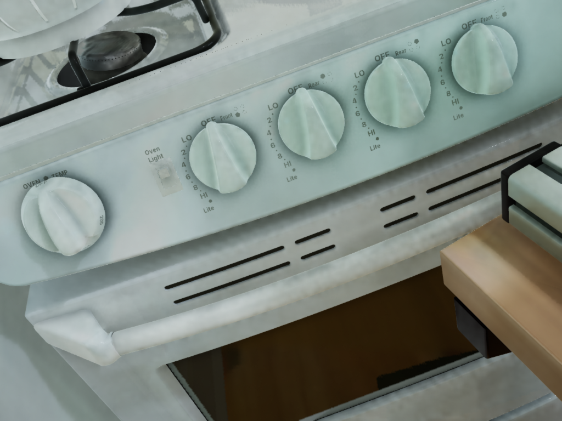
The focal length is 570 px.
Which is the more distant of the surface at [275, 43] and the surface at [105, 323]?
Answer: Looks like the surface at [105, 323].
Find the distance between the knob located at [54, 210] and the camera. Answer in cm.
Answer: Estimated at 41.3 centimetres.
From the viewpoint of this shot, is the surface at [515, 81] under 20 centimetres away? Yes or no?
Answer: no
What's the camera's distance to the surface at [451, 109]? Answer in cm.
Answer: Its depth is about 45.2 centimetres.
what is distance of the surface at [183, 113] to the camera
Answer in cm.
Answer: It's 43.4 centimetres away.
